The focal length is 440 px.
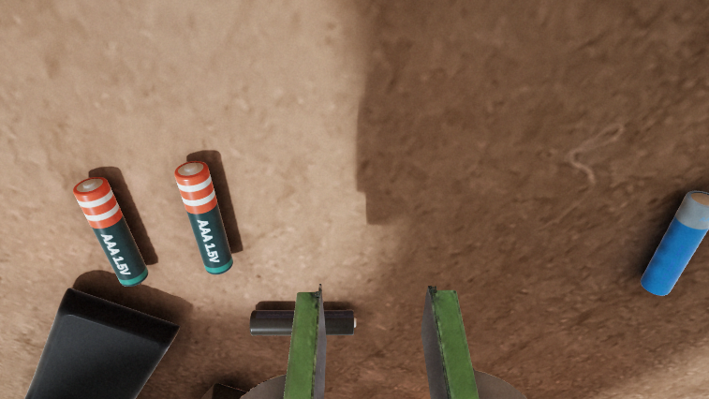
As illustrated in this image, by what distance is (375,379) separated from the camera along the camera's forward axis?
0.729 ft

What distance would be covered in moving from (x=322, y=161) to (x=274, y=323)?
0.077m

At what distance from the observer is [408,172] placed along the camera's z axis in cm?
14.6

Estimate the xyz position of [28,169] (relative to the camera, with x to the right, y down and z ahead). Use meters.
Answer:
(-0.108, -0.010, 0.144)

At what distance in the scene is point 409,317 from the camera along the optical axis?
193mm

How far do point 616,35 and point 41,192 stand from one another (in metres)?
0.187

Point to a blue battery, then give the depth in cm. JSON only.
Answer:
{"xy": [698, 221], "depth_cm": 14.7}

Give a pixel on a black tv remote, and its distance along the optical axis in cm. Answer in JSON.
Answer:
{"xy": [111, 349], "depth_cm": 17.6}

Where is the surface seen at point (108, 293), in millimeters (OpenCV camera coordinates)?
(-103, 39, 181)

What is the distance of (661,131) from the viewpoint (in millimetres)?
138

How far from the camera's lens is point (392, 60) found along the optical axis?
4.86 inches

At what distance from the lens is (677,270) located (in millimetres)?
160

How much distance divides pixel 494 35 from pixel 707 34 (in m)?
0.058

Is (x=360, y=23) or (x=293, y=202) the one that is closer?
(x=360, y=23)

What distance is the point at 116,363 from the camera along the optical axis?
0.598 ft

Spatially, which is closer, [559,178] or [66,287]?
[559,178]

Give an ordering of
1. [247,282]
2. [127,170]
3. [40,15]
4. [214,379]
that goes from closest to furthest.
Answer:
1. [40,15]
2. [127,170]
3. [247,282]
4. [214,379]

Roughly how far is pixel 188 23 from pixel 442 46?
0.227 feet

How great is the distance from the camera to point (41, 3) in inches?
4.47
